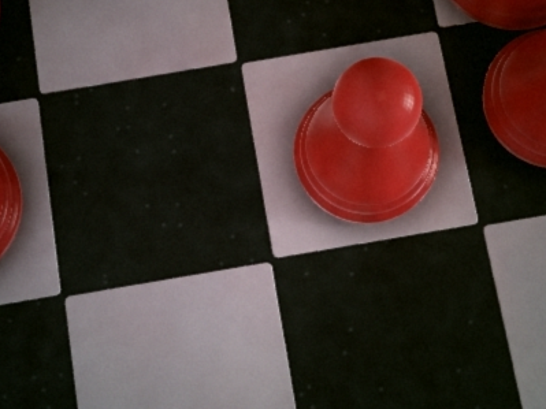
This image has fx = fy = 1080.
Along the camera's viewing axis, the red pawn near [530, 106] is 106 mm out.
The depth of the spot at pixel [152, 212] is 113 mm.
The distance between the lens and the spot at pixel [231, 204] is 113 mm.
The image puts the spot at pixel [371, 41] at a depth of 116 mm.
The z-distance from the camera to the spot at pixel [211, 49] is 116 mm.
